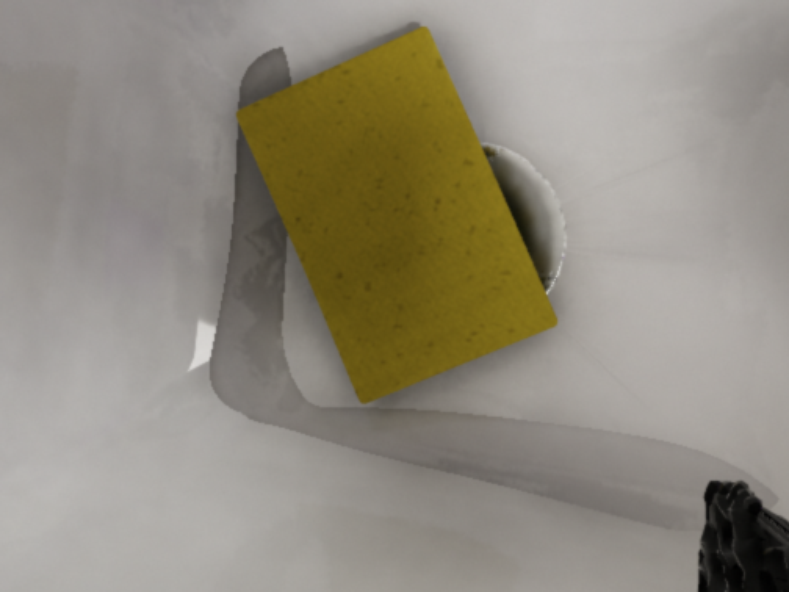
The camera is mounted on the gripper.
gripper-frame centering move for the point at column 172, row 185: left by 0.074 metres, then down by 0.042 metres
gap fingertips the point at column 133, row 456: 0.221 metres
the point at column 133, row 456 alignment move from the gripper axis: left by 0.086 metres, then down by 0.126 metres
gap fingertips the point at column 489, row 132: 0.219 metres
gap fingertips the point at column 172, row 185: 0.224 metres
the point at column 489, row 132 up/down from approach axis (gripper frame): down by 0.024 metres
